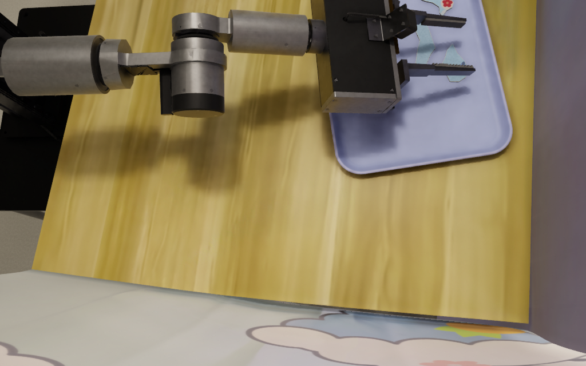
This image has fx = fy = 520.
What is the distance between the camera and point column 35, row 140? Use a full sentence.
In camera coordinates, point column 35, row 140 has a depth of 1182 millimetres.
What is the distance between the camera and point column 418, row 120? Use a full sentence.
In camera coordinates, point column 418, row 120 has a depth of 649 millimetres.
What is the distance between the camera and point column 236, row 25? Use a full sentence.
In camera coordinates, point column 236, row 25 has a depth of 529 millimetres.
What is the distance between the camera and point column 115, row 66? Use a full sentence.
In camera coordinates, point column 115, row 66 has a depth of 517 millimetres.
